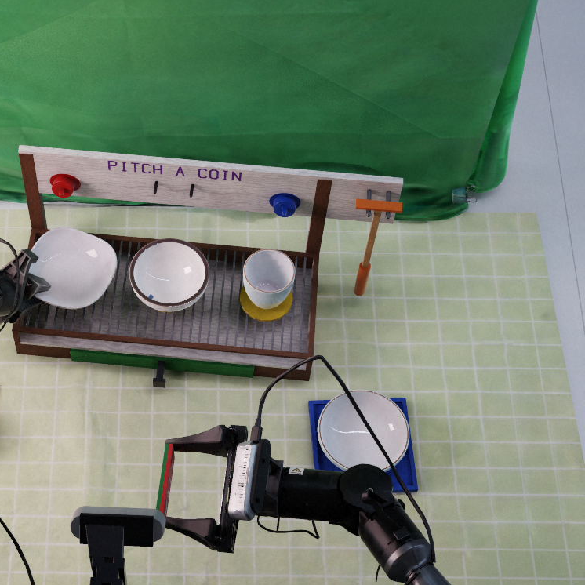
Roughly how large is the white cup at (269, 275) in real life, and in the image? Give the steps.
True size ≈ 8.6 cm
Opposite edges: (269, 248), (269, 308)
Size in the image = 308 - 248 = 60 px
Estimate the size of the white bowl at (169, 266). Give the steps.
True size ≈ 11.3 cm
Opposite edges: (129, 274), (209, 274)
Size in the image = 209 - 129 = 80 px
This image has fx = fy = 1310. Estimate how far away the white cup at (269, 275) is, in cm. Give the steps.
Depth = focal length × true size / size in the image = 1310 × 8.6 / 60 = 187.8 cm
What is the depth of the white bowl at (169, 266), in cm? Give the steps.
Depth = focal length × true size / size in the image = 1310 × 11.3 / 80 = 185.0 cm
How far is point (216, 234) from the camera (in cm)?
203.9
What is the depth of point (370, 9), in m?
1.70
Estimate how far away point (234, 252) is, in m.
1.94
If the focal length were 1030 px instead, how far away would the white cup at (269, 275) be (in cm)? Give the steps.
Depth = focal length × true size / size in the image = 1030 × 8.6 / 60 = 147.6 cm
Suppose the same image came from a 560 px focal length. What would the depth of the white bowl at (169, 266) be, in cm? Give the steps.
Depth = focal length × true size / size in the image = 560 × 11.3 / 80 = 79.1 cm
